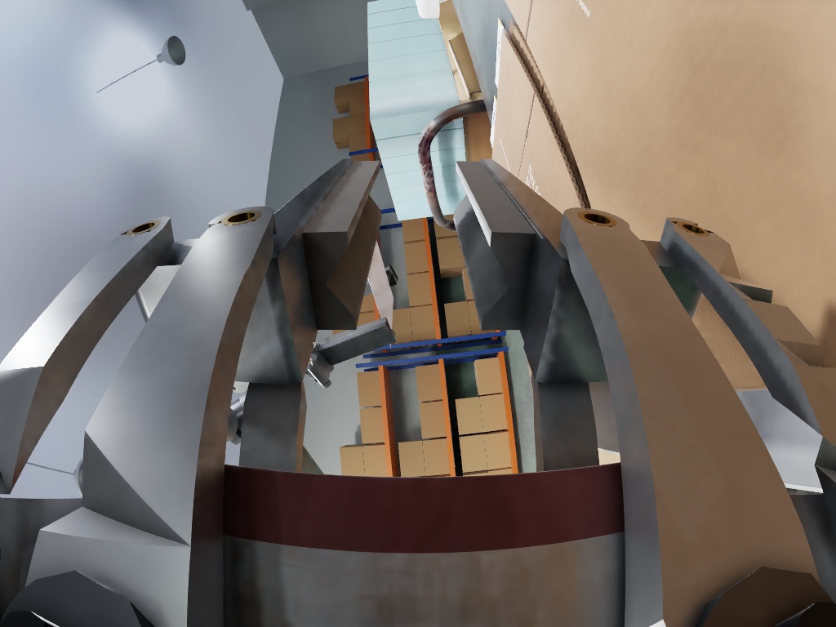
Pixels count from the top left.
Q1. Operator question: is point (620, 6) to the gripper's left in this view?
A1. No

Q2. gripper has to go left to reach point (585, 153)?
A2. No

Q3. Check whether the end effector's approach axis comes within 1.9 inches of point (591, 97).
A3. No

Q4. Along the tool's pointing axis, how far past the tip is point (620, 6)?
A4. ~0.4 inches

Q5. how far is point (585, 153) in front of gripper along the direction its pointing
A5. ~2.0 inches

